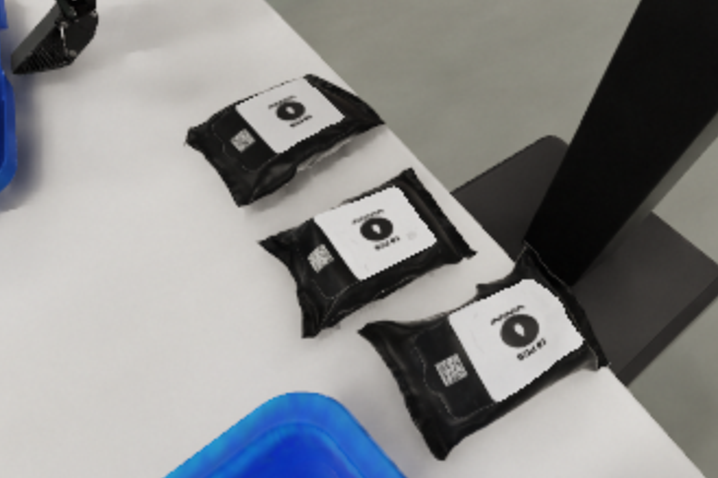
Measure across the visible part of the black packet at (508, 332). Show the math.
Actual size ≈ 12.4 cm
Opposite edges: (401, 394), (573, 295)
Size in the image = √((573 - 401)² + (394 - 295)²) = 198 px
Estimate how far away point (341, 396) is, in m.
0.249
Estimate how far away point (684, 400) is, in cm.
103.0
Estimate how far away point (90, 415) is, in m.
0.237
